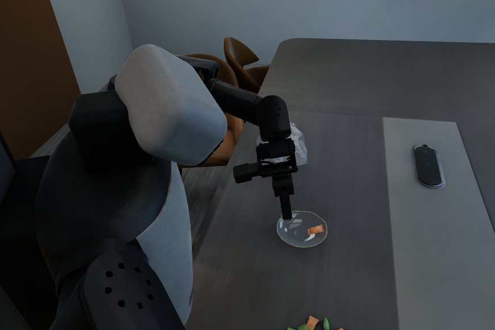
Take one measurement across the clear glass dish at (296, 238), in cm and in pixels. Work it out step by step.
Physical span ≈ 15.4 cm
Edge pixels: (276, 229), (327, 229)
Span in pixels = 327 - 276 = 51 px
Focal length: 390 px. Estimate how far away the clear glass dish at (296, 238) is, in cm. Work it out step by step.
Depth = focal length · physical span / span in pixels = 390 · 15.4 / 51 = 117.8 cm
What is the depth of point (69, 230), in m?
0.45
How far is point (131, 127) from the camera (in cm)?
47.4
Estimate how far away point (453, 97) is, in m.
1.84
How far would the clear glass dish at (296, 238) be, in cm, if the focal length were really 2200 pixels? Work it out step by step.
Depth = focal length · physical span / span in pixels = 2200 · 15.4 / 51 = 664.3 cm
